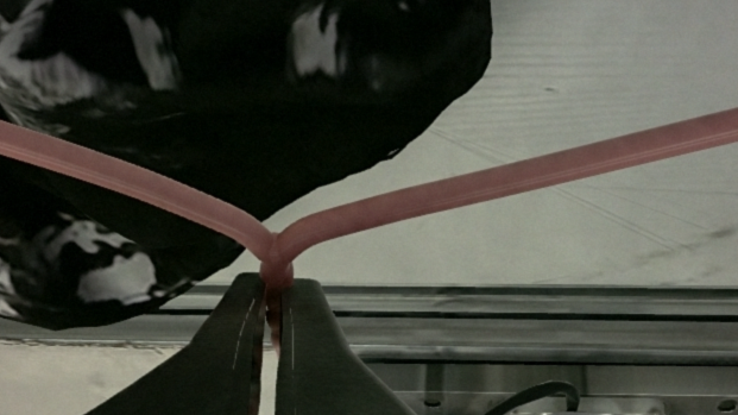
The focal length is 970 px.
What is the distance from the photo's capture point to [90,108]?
25.0 cm

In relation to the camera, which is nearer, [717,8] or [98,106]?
[98,106]

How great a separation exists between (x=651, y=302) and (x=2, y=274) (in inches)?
9.99

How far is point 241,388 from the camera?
0.322 feet

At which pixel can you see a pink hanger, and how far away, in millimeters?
(689, 137), 117 millimeters

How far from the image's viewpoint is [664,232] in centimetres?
35.0

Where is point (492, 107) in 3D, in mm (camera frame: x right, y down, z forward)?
(40, -32, 311)

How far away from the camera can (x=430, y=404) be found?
0.42 meters

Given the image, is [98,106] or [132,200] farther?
[132,200]

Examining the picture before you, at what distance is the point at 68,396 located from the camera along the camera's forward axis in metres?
0.48

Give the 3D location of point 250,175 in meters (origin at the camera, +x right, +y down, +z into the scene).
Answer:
(-0.034, -0.009, 0.276)

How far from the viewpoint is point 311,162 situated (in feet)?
0.89

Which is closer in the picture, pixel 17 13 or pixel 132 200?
pixel 17 13

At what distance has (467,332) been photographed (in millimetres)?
418

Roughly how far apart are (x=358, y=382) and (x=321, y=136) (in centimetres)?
16.5

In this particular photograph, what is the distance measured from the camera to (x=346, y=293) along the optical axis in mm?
425

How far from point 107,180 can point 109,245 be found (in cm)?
22.9

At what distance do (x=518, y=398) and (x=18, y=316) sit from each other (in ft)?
0.61
